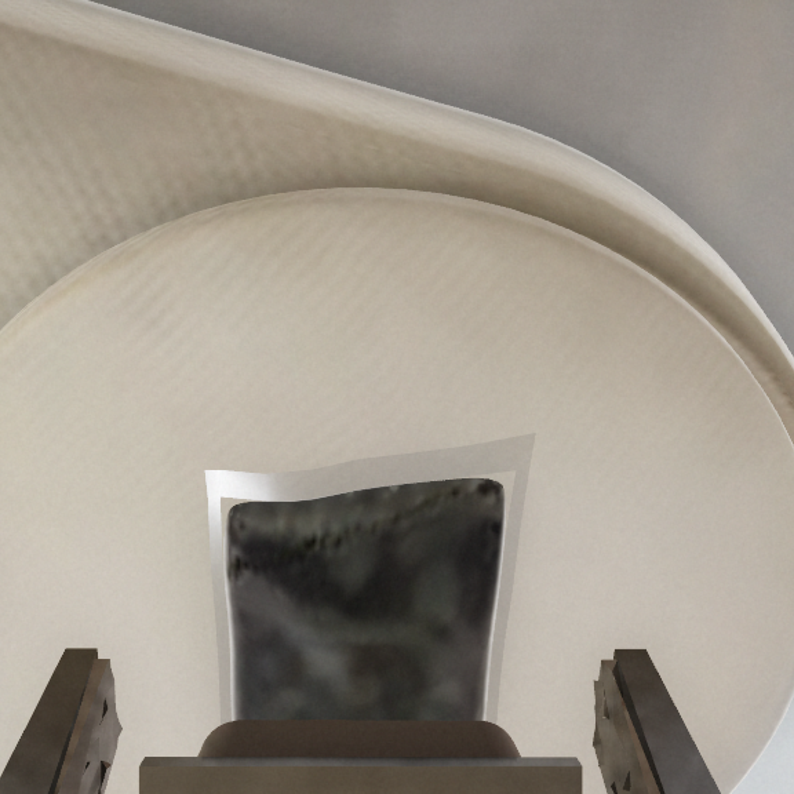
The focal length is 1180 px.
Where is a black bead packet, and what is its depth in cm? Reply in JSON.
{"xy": [308, 569], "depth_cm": 16.2}
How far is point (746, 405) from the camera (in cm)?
16.5
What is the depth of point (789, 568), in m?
0.178
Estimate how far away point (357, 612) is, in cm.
16.3
